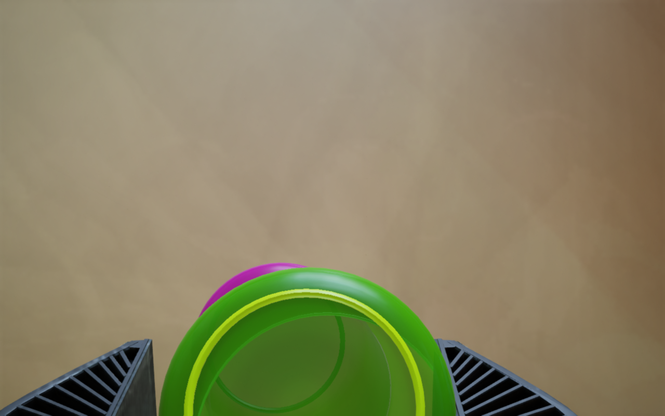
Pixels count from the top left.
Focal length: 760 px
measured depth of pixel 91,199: 36.0 cm
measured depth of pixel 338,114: 37.1 cm
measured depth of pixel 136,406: 16.0 cm
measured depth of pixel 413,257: 34.1 cm
